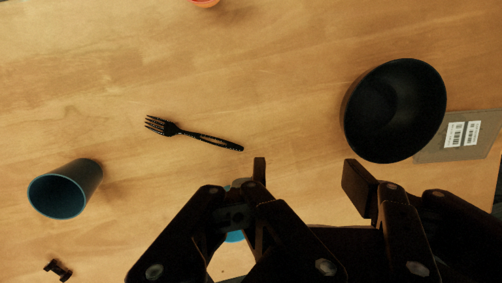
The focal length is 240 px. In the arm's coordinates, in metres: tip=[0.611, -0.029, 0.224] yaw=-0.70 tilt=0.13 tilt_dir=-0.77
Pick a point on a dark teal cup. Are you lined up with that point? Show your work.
Dark teal cup: at (60, 197)
Going straight down, the gripper lands at: (255, 100)
Error right in the image: about -0.323 m
Error up in the image: about -0.145 m
Image right, in the arm's axes = (cos(yaw), sin(yaw)) = (cos(-0.70), sin(-0.70)) = (0.765, -0.644)
Image up, in the arm's axes = (-sin(yaw), cos(yaw)) = (0.644, 0.765)
Move = error right * image right + error up * image up = -0.323 * (0.765, -0.644) + (-0.145) * (0.644, 0.765) = (-0.340, 0.097) m
Target = tip + move = (0.611, -0.029) + (-0.340, 0.097) = (0.271, 0.068) m
Length of the move = sqrt((-0.340)^2 + 0.097^2) = 0.354 m
Lined up (within 0.02 m)? 0.354 >= 0.02, so no
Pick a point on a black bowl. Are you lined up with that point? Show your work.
Black bowl: at (381, 120)
Going straight down, the gripper lands at: (255, 100)
Error right in the image: about 0.239 m
Error up in the image: about -0.038 m
Image right, in the arm's axes = (cos(yaw), sin(yaw)) = (cos(-0.70), sin(-0.70)) = (0.765, -0.644)
Image up, in the arm's axes = (-sin(yaw), cos(yaw)) = (0.644, 0.765)
Move = error right * image right + error up * image up = 0.239 * (0.765, -0.644) + (-0.038) * (0.644, 0.765) = (0.158, -0.183) m
Target = tip + move = (0.611, -0.029) + (0.158, -0.183) = (0.769, -0.212) m
Length of the move = sqrt(0.158^2 + (-0.183)^2) = 0.242 m
Lined up (within 0.02 m)? 0.242 >= 0.02, so no
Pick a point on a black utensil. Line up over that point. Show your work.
Black utensil: at (172, 130)
Going straight down, the gripper lands at: (255, 100)
Error right in the image: about -0.142 m
Error up in the image: about -0.045 m
Image right, in the arm's axes = (cos(yaw), sin(yaw)) = (cos(-0.70), sin(-0.70)) = (0.765, -0.644)
Image up, in the arm's axes = (-sin(yaw), cos(yaw)) = (0.644, 0.765)
Move = error right * image right + error up * image up = -0.142 * (0.765, -0.644) + (-0.045) * (0.644, 0.765) = (-0.138, 0.057) m
Target = tip + move = (0.611, -0.029) + (-0.138, 0.057) = (0.473, 0.028) m
Length of the move = sqrt((-0.138)^2 + 0.057^2) = 0.149 m
Lined up already (within 0.02 m)? 0.149 >= 0.02, so no
